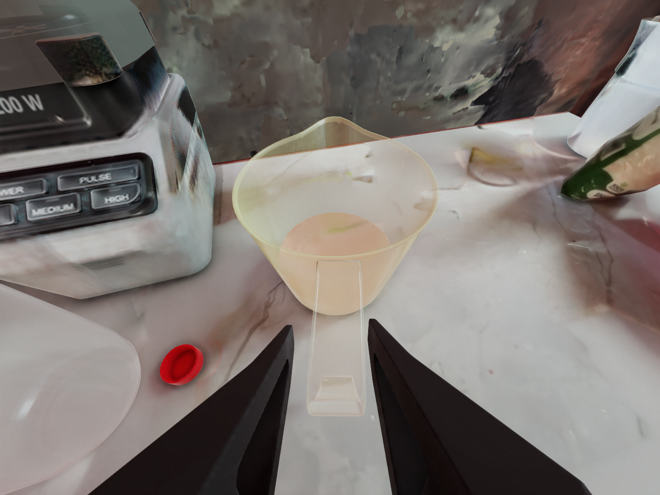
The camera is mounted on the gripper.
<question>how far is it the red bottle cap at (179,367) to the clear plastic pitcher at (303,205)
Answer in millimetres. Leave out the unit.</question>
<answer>191</answer>
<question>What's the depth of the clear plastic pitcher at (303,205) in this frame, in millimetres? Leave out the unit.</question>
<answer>248</answer>
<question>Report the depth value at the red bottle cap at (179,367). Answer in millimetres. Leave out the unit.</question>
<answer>203</answer>
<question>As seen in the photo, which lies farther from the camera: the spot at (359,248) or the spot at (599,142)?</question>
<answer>spot at (599,142)</answer>
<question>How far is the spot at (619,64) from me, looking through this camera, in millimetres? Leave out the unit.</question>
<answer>332</answer>
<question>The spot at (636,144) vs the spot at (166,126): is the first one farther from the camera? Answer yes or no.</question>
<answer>Yes</answer>
